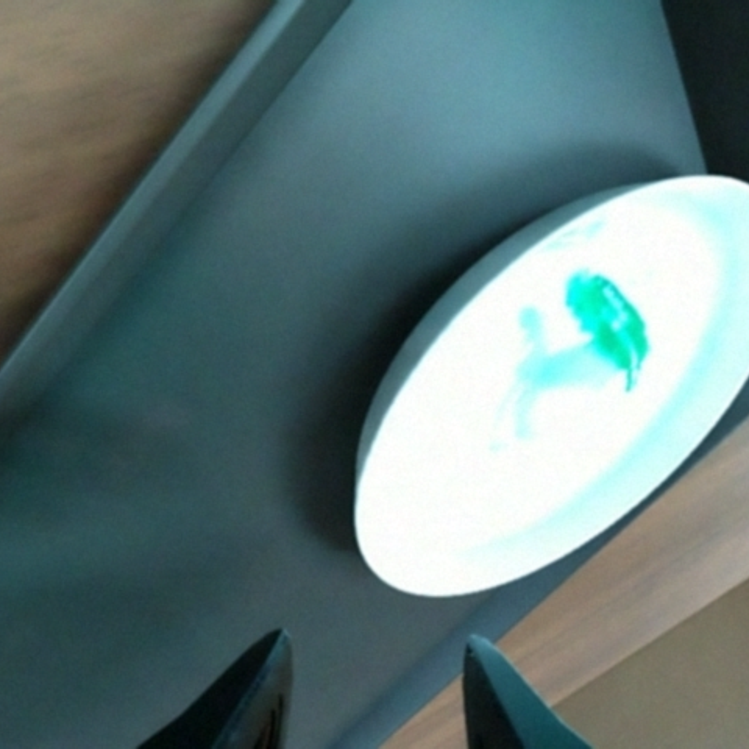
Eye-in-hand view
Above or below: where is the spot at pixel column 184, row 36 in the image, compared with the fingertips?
Above.
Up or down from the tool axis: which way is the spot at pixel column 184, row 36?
up
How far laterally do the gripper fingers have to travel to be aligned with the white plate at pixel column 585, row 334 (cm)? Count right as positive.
7.4
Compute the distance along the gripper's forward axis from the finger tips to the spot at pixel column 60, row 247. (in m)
0.017
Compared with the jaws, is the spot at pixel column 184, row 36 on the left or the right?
left
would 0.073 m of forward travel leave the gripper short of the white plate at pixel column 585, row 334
Yep.
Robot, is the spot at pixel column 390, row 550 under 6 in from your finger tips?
Yep.
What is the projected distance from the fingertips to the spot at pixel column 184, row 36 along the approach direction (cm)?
1.5
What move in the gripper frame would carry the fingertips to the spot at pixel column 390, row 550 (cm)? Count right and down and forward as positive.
0.3, 2.8, 8.4
